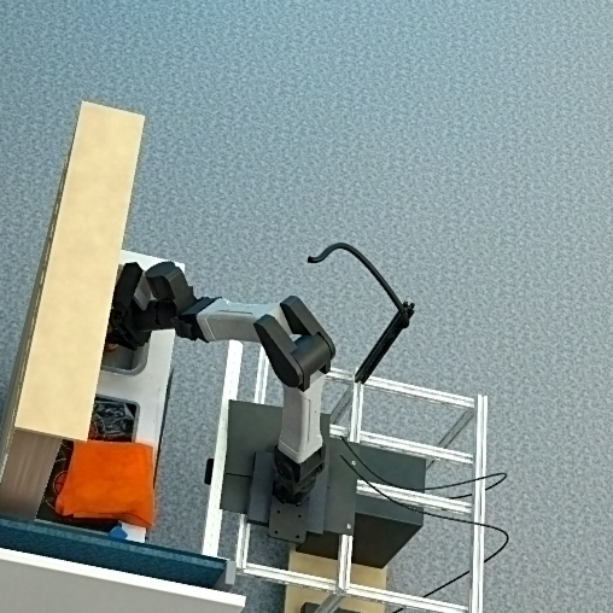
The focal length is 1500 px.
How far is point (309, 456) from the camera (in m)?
2.64
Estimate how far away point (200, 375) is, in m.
3.57
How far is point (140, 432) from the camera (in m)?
2.74
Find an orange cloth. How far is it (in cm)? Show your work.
Location: (92, 463)
Endpoints: (66, 473), (153, 487)
Span in pixels = √((153 − 66)² + (487 − 473)²) = 88 px
Real span ≈ 15.6 cm
Distance = focal length × real span ÷ span in pixels = 1500 × 15.6 ÷ 88 = 265.9 cm
